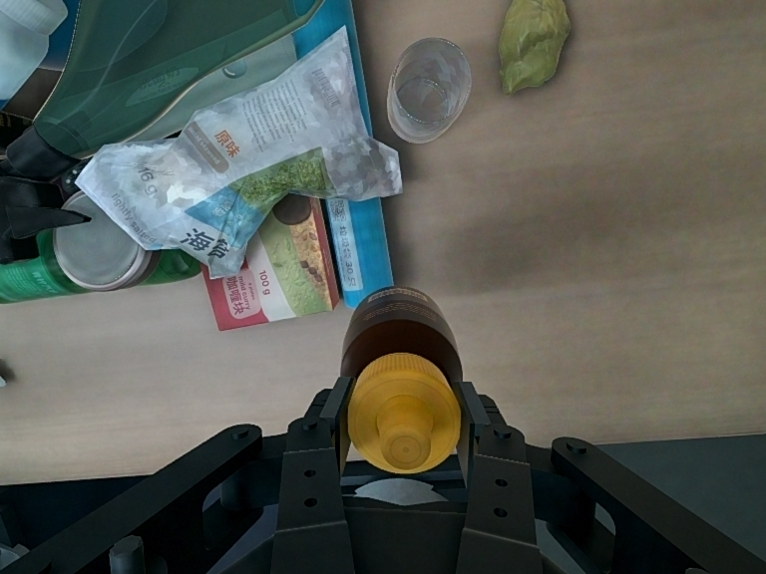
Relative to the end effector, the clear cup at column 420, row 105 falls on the right.
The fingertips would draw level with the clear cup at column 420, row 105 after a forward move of 0.167 meters.
